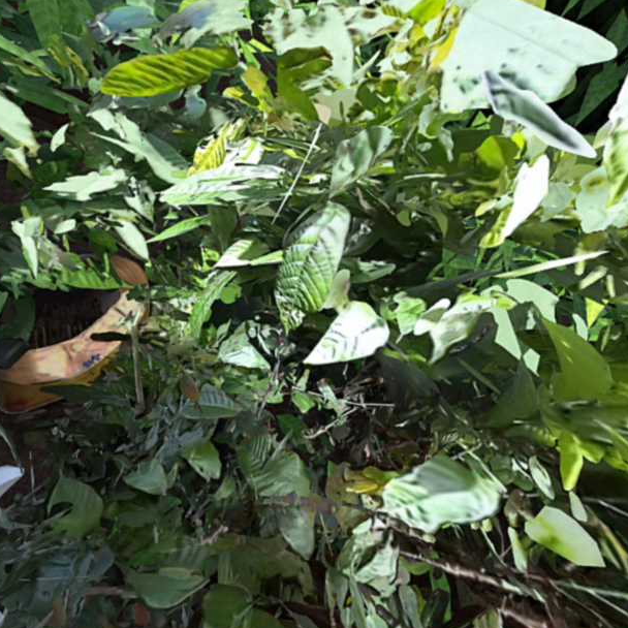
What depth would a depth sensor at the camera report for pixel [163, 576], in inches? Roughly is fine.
16 inches
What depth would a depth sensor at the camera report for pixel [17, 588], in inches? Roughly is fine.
14 inches
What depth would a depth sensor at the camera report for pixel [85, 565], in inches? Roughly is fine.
15 inches
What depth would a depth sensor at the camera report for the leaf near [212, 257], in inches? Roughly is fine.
18 inches
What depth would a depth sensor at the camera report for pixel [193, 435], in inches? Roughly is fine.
22 inches
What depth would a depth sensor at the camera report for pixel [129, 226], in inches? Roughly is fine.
27 inches
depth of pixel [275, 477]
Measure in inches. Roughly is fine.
17 inches
